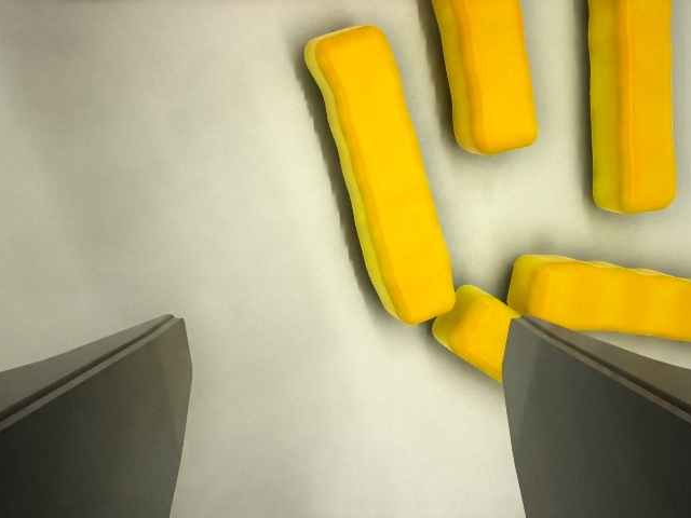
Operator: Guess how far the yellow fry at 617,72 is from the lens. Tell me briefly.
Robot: 17.6 centimetres.
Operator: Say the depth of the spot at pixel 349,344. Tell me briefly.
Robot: The camera is 18.3 centimetres from the spot at pixel 349,344.
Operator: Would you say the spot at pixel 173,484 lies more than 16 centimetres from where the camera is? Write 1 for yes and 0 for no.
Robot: 0
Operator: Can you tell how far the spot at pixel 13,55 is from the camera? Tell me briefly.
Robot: 15.9 centimetres.
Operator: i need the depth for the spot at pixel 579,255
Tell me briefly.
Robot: 19.3 centimetres from the camera.
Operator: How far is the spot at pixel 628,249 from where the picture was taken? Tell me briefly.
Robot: Close to 19.5 centimetres.
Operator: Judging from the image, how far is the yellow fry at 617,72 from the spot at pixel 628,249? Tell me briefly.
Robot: It comes to 3.8 centimetres.
